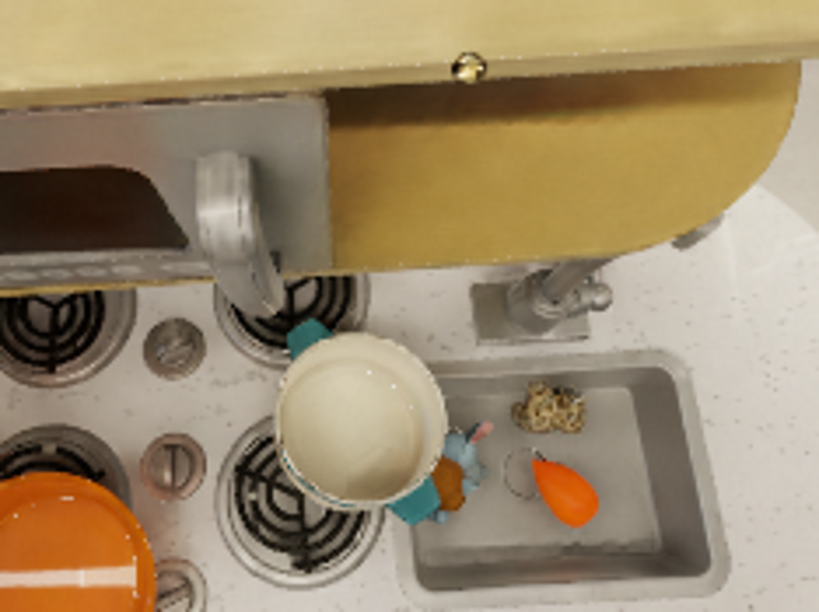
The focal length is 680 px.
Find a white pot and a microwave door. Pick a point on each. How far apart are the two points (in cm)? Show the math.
White pot: pixel (372, 428), depth ~ 53.6 cm
Microwave door: pixel (29, 211), depth ~ 26.1 cm
Offset across the image ~ 21.6 cm
Depth offset = 53.6 - 26.1 = 27.5 cm
Straight-line distance = sqrt(offset across the image**2 + depth offset**2) = sqrt(21.6**2 + 27.5**2) = 35.0 cm
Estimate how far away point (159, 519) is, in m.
0.534
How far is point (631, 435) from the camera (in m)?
0.607
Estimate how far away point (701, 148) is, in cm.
35.0
